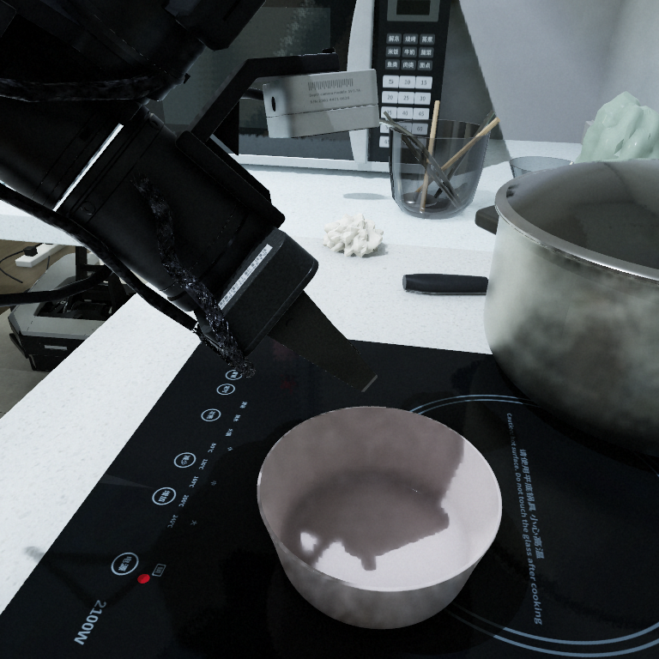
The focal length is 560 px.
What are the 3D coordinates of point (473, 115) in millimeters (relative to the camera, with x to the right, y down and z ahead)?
(308, -458, 1189)

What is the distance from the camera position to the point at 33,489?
33.1 cm

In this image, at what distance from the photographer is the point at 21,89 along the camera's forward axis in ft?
0.540

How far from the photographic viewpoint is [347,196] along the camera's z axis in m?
0.840

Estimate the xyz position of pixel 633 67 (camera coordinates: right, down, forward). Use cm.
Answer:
(51.2, -44.1, 93.5)

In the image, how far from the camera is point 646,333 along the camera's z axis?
29.6 cm

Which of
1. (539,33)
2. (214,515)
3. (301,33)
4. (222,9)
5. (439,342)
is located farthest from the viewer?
(539,33)

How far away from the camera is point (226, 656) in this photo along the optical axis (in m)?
0.244

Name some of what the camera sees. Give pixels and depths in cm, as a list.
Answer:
- black-handled utensil [480,282]: 55.2 cm
- transparent container [440,169]: 69.6 cm
- cooking pot [548,319]: 33.8 cm
- pink bowl [404,509]: 31.3 cm

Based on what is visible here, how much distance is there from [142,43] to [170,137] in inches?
1.57

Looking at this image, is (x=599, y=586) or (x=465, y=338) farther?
(x=465, y=338)

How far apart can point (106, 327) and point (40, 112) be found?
330 mm

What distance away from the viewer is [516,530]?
0.304m

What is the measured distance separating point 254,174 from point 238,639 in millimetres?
801

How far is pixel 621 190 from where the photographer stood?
0.338m

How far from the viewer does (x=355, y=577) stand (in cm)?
27.5

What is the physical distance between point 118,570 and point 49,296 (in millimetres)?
145

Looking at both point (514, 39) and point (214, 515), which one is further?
point (514, 39)
